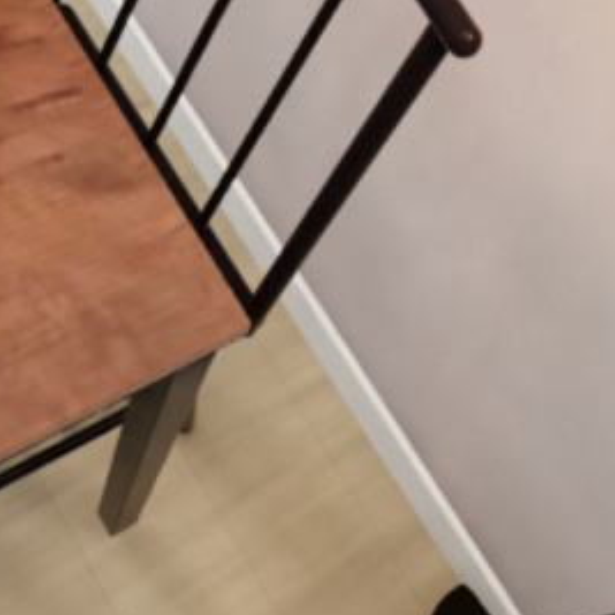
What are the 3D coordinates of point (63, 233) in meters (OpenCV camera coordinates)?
(-0.172, -0.052, 0.743)

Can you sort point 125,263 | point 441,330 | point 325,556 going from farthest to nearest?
point 325,556, point 441,330, point 125,263

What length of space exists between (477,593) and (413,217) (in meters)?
0.58

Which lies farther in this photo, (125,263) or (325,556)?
(325,556)

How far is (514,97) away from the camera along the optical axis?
94.1 centimetres

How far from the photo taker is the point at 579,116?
0.88 meters

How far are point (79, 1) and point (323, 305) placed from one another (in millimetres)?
675

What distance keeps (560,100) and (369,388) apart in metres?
0.67

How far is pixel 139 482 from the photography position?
1.14m

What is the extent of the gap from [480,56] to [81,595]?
0.86 metres

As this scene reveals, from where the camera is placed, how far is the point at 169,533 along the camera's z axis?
142.7cm

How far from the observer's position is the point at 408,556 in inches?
58.75

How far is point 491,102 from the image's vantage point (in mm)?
972

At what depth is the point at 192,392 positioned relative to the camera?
2.922 feet

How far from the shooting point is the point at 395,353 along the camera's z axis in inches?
54.10

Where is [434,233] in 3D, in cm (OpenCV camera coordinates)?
(14.1, -8.2, 116.1)

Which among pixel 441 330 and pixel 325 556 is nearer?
pixel 441 330

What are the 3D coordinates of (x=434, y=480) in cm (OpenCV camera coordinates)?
(17.4, 23.6, 144.5)

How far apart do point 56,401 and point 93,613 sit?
0.76 meters

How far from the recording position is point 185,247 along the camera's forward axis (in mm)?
761

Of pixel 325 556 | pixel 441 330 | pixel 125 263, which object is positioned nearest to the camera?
pixel 125 263

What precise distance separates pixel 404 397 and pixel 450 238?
0.34 meters
